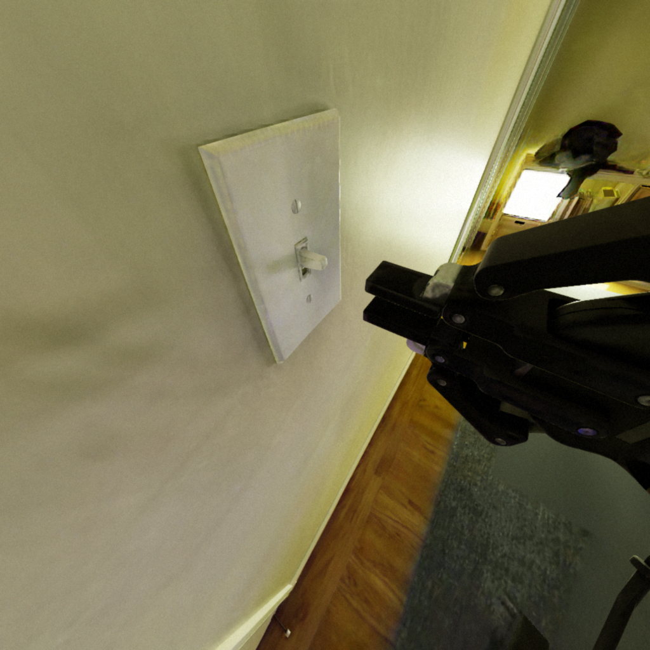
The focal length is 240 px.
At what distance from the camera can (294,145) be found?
0.100 meters

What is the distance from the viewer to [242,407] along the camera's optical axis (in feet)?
0.507

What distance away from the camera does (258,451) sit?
0.200 meters

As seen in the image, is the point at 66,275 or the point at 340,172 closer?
the point at 66,275

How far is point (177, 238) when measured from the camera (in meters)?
0.081

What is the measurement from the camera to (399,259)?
1.120ft

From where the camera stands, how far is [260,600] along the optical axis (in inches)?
19.61

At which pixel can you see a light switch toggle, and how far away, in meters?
(305,261), 0.136 meters

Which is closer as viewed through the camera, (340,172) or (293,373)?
(340,172)

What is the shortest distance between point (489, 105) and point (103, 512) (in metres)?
0.712

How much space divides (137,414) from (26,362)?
4.2 cm

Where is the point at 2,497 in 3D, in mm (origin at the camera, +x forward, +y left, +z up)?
(69, 94, -50)

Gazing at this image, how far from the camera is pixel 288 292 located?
0.140 m

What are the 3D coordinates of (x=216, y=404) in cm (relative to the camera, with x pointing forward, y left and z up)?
(13.2, 6.0, -4.4)

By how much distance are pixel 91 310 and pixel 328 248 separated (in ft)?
0.397

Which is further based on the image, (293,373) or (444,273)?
(293,373)

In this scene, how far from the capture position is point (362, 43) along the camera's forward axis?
0.116 metres

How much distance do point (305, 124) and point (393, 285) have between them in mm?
80
